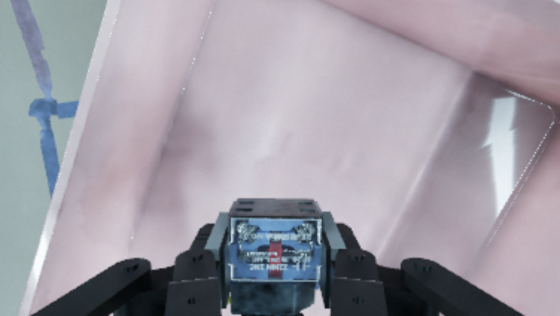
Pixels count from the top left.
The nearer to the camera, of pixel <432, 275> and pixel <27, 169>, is pixel <432, 275>.
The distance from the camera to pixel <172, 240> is 9.4 inches.
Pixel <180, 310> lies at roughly 3.1 inches from the camera.
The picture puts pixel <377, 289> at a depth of 3.5 inches.
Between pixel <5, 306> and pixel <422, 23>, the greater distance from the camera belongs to pixel <5, 306>.
